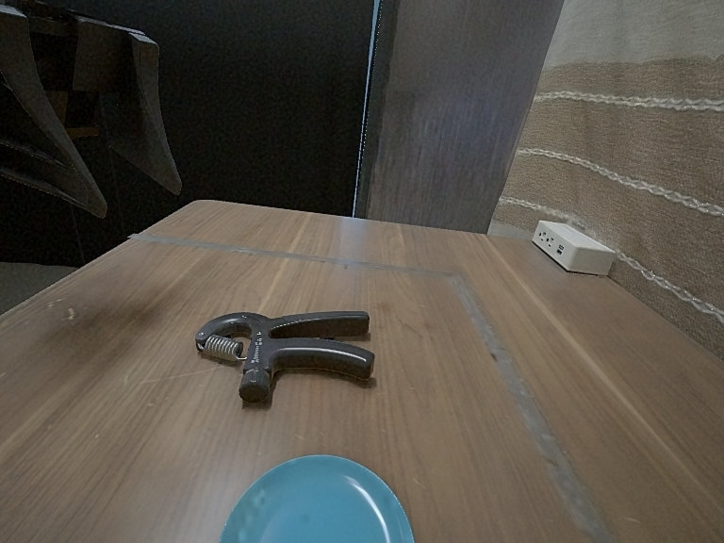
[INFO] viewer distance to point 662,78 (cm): 49.3
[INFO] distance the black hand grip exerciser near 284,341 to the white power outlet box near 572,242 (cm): 50.8
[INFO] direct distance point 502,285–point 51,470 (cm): 49.8
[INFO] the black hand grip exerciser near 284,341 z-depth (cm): 30.1
